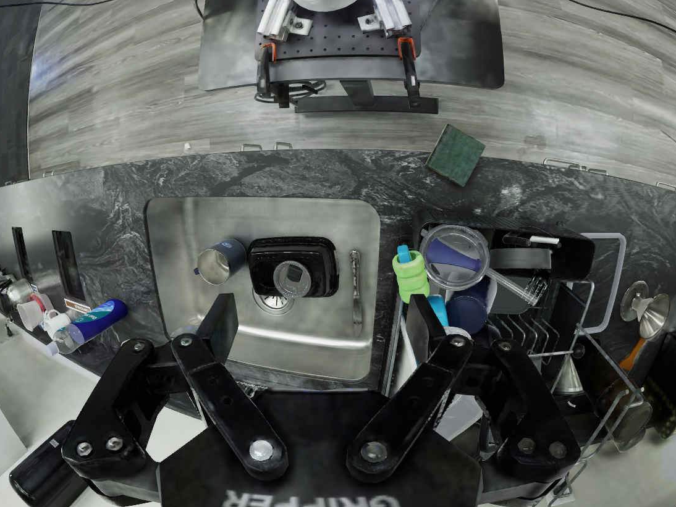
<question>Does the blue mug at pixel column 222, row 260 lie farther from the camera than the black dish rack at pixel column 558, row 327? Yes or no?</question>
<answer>yes</answer>
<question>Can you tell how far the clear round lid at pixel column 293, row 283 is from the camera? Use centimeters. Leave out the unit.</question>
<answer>68.6</answer>
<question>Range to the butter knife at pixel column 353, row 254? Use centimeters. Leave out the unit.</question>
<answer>69.0</answer>
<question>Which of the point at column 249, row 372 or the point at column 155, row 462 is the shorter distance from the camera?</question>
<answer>point at column 155, row 462</answer>
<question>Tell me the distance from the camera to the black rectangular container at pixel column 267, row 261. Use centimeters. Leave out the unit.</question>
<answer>68.9</answer>
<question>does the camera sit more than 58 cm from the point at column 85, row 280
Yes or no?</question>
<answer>yes</answer>
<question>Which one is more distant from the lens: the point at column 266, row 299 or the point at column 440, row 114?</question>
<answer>point at column 440, row 114</answer>
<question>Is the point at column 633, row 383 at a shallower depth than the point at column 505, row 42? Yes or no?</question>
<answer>yes</answer>
